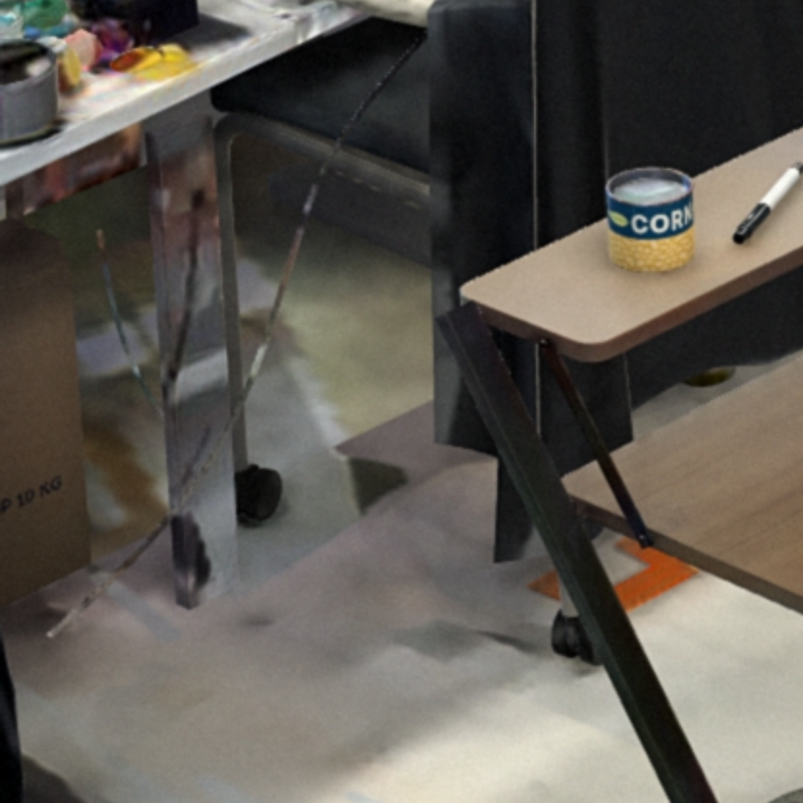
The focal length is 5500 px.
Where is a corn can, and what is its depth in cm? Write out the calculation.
Location: (654, 215)
Endpoints: (607, 220), (694, 220)
Apparent size = 694 − 607 = 87 px
Real size ≈ 6.4 cm
Depth = focal length × real size ÷ apparent size = 5500 × 6.4 ÷ 87 = 404.6 cm
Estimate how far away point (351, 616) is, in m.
5.29
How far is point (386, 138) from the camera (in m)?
5.13
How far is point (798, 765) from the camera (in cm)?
502.6
